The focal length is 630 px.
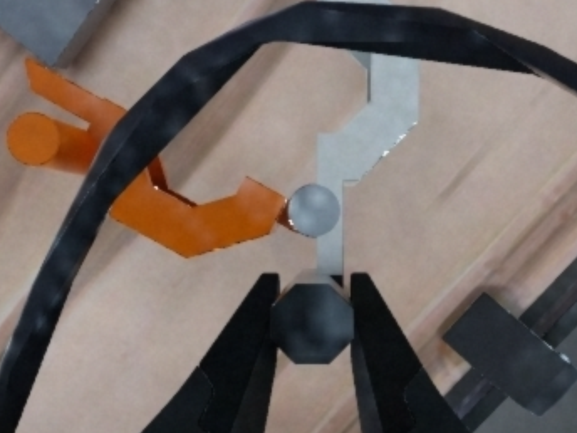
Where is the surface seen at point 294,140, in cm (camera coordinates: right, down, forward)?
(0.2, -2.7, 22.2)

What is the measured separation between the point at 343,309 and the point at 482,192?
11.3cm

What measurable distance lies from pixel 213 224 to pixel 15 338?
0.08 m

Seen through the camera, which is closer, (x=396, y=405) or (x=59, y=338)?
(x=396, y=405)

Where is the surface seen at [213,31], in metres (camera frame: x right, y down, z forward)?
(-0.025, -0.062, 0.217)

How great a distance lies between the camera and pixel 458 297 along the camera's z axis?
22.8 cm

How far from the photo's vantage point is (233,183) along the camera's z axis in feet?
0.74

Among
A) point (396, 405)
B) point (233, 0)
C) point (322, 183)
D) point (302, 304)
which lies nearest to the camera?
point (396, 405)

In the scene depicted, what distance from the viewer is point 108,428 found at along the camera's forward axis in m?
0.24

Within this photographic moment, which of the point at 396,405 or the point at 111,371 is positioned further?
the point at 111,371

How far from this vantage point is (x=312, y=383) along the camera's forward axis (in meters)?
0.24

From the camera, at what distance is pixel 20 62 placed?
8.74 inches

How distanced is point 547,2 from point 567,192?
0.07 metres

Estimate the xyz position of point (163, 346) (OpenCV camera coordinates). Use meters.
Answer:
(-0.047, 0.049, 0.237)

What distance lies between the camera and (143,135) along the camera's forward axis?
3.07 inches

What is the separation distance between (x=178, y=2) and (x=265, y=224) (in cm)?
10.2

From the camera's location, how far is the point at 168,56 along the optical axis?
21.9 centimetres

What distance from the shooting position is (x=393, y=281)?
228mm

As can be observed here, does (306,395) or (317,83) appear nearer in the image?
(317,83)

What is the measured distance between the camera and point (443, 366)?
0.23 metres

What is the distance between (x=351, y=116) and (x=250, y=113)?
35mm

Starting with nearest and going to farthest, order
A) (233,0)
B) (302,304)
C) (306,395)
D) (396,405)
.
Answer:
(396,405)
(302,304)
(233,0)
(306,395)

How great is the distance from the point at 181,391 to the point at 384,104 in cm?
8.1
